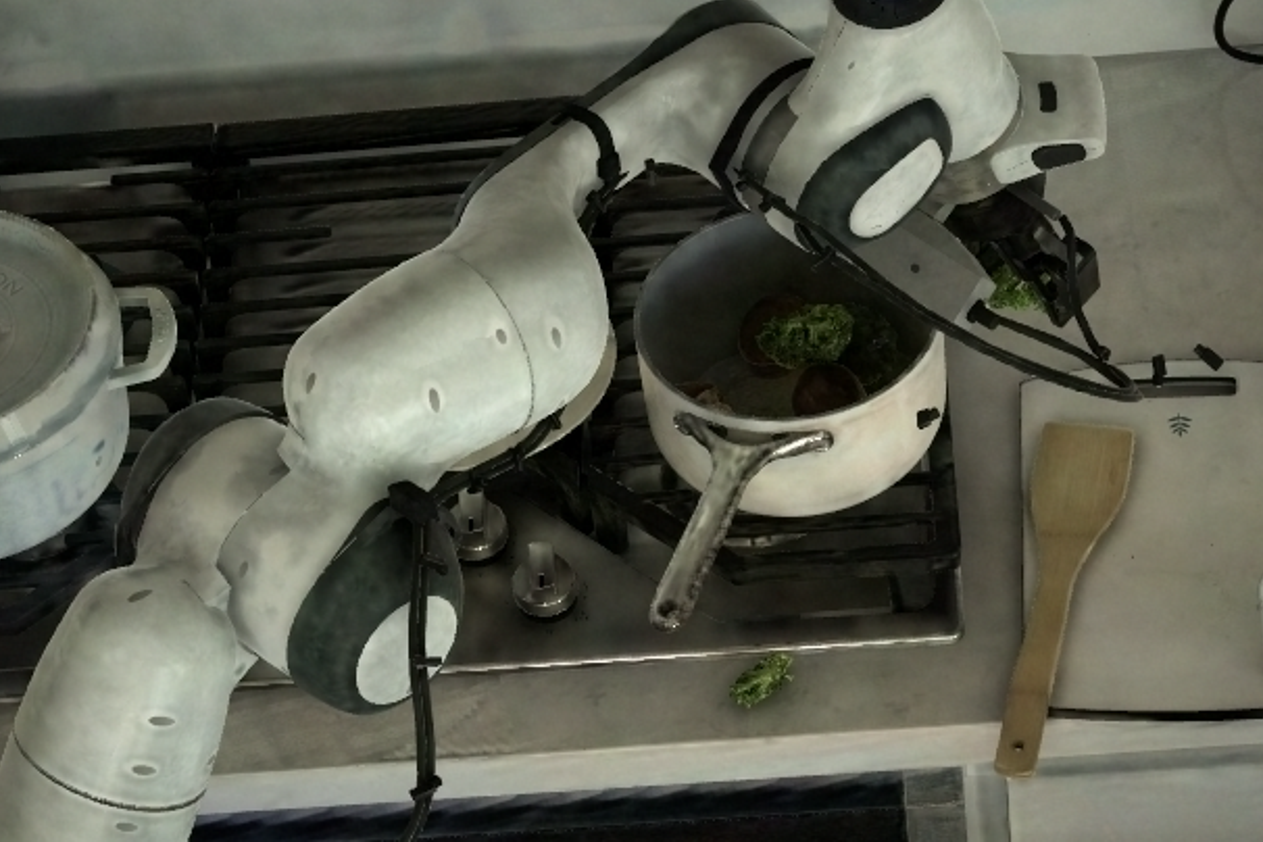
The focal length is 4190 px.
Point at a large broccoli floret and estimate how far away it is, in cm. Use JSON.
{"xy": [820, 334], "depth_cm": 275.9}
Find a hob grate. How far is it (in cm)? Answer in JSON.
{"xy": [76, 151], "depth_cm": 306.2}
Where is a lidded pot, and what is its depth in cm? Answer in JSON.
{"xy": [32, 507], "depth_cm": 274.0}
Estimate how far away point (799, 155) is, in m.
2.371
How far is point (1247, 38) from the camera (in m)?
3.072
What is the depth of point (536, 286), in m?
2.257
